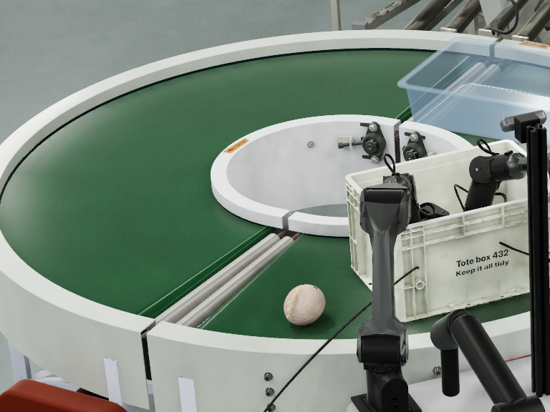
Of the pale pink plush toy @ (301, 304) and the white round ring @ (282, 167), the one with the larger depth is the white round ring.
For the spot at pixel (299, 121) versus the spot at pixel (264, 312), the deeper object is the spot at pixel (299, 121).
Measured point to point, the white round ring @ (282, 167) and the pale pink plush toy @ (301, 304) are 0.97 m apart.
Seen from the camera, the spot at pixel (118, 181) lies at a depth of 5.13 m.
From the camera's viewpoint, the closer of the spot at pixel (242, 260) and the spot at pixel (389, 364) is the spot at pixel (389, 364).
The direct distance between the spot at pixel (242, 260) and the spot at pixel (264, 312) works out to 0.26 m.
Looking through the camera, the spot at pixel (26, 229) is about 4.93 m away.
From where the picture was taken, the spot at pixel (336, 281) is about 4.58 m away.
